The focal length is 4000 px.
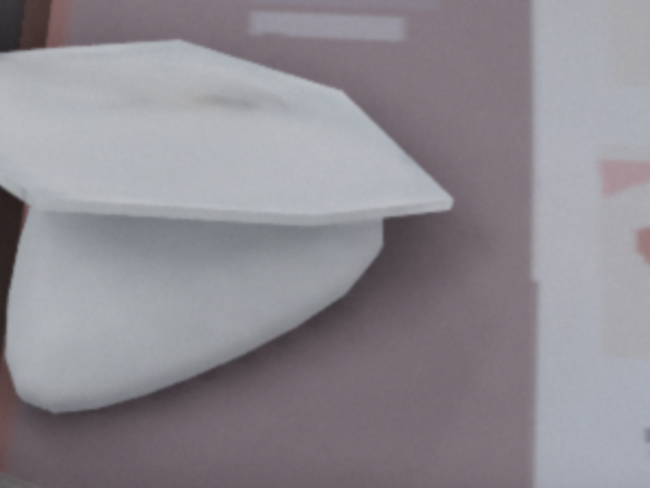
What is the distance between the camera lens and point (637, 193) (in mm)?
702

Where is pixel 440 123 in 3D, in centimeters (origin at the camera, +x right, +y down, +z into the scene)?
(2.1, -2.1, 71.3)

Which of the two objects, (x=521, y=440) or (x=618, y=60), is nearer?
(x=521, y=440)

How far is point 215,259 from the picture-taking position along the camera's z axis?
0.66 m

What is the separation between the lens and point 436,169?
705mm

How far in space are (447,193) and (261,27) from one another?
67 mm

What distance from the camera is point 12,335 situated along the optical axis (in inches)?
25.97

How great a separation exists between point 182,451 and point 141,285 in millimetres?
28

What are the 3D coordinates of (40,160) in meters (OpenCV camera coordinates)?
(-0.046, -0.014, 0.648)

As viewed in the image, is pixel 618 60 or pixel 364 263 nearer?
pixel 364 263

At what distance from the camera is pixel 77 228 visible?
26.26 inches

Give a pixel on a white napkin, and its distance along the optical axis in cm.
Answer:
(224, 252), 66.5 cm

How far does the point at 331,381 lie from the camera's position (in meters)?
0.67

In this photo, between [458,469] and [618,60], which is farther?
[618,60]

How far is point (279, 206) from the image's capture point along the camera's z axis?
0.65 m

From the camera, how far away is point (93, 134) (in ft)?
2.17

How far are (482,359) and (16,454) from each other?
0.08m

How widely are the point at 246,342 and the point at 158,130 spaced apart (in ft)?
0.13
